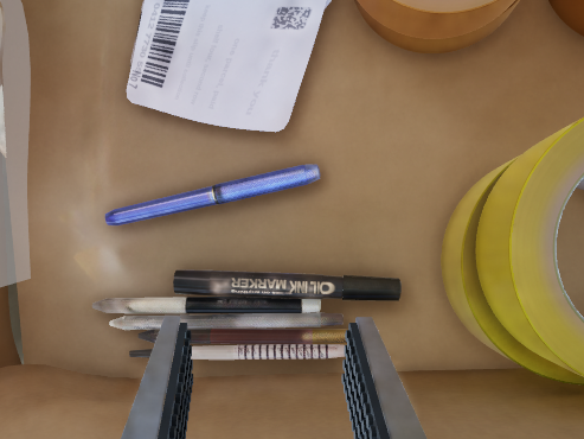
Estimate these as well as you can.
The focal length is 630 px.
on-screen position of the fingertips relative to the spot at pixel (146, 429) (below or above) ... Above.
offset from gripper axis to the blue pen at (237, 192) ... 1.3cm left, 2.6cm down.
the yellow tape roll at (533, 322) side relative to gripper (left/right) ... Right.
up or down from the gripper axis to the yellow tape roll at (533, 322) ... Down.
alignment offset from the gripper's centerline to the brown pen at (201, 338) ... 3.4cm left, 10.6cm down.
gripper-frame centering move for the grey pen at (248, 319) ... 0.6cm left, 9.4cm down.
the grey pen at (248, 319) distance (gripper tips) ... 19.8cm.
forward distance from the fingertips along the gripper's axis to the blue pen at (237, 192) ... 20.6cm.
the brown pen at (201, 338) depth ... 37.8cm.
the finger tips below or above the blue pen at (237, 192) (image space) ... Below.
